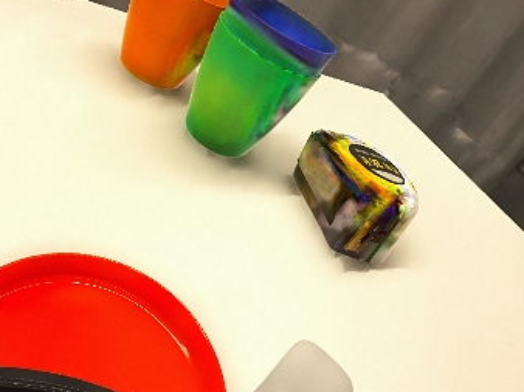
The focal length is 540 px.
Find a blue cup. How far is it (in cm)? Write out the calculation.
Location: (282, 48)
Edge pixels: (228, 2), (327, 63)
Apparent size = sqrt((327 - 228)^2 + (63 - 2)^2) = 116 px
Physical size ≈ 7.2 cm
Distance = focal length * physical size / apparent size = 540 * 7.2 / 116 = 33.5 cm
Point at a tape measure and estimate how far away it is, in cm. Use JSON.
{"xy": [365, 200], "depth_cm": 32.6}
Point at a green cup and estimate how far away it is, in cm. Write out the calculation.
Location: (230, 107)
Edge pixels: (198, 69), (281, 120)
Apparent size = sqrt((281 - 198)^2 + (120 - 69)^2) = 97 px
Physical size ≈ 6.3 cm
Distance = focal length * physical size / apparent size = 540 * 6.3 / 97 = 35.1 cm
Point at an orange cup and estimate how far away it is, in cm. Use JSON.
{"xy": [185, 14], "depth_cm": 35.7}
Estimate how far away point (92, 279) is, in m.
0.221
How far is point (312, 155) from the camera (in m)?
0.372
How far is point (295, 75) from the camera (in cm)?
32.5
